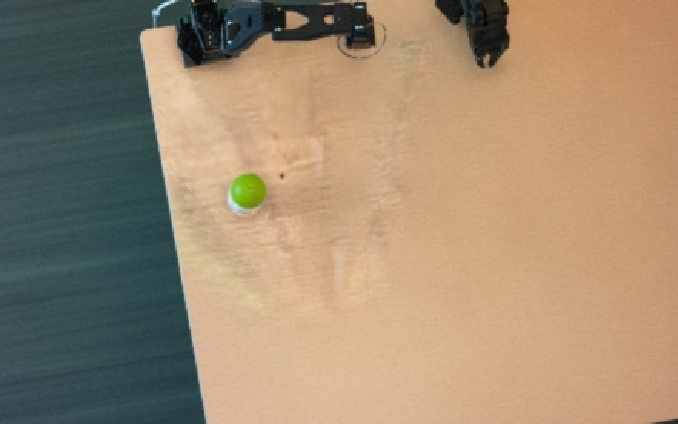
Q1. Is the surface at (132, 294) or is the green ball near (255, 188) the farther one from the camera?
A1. the surface at (132, 294)

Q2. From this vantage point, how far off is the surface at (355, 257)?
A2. 11.0 feet

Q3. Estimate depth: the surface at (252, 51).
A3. 11.1 feet

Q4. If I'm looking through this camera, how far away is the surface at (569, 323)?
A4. 11.1 feet

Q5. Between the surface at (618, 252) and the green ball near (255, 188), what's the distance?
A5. 2.2 feet

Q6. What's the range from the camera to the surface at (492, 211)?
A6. 11.2 feet

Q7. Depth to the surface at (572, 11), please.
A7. 11.4 feet

